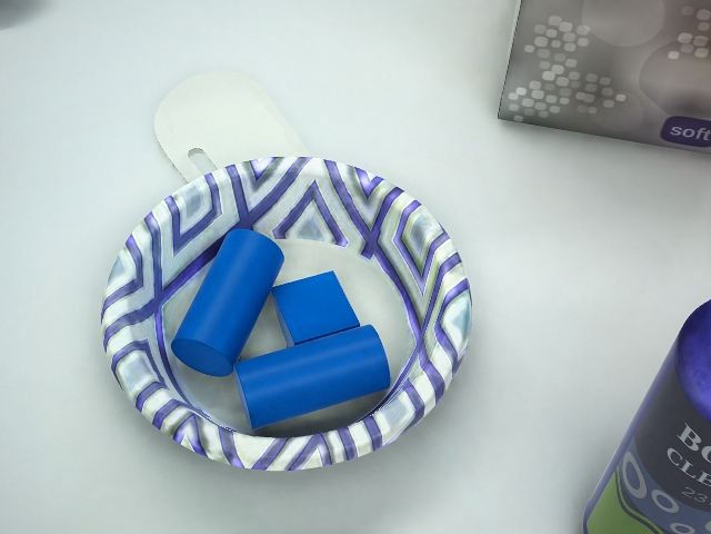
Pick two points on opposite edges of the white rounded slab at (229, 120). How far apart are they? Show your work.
Physical size ≈ 6.4 cm
Edges: (155, 136), (277, 110)
Apparent size = √((277 − 155)² + (136 − 110)²) = 125 px
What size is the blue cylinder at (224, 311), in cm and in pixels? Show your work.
Physical size ≈ 6.5 cm
Edges: (195, 370), (263, 234)
Apparent size = √((263 − 195)² + (370 − 234)²) = 152 px
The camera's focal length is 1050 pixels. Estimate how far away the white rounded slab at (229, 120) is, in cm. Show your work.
Depth = focal length × physical size / apparent size = 1050 × 6.4 / 125 = 53.8 cm
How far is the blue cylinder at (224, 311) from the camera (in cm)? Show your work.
Depth = focal length × physical size / apparent size = 1050 × 6.5 / 152 = 44.9 cm
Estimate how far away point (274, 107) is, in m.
0.55
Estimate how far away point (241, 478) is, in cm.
42.7
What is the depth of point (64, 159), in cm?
52.2
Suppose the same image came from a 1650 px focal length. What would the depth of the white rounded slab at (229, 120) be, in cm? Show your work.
Depth = focal length × physical size / apparent size = 1650 × 6.4 / 125 = 84.5 cm
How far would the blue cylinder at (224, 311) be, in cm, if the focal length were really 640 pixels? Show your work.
Depth = focal length × physical size / apparent size = 640 × 6.5 / 152 = 27.4 cm
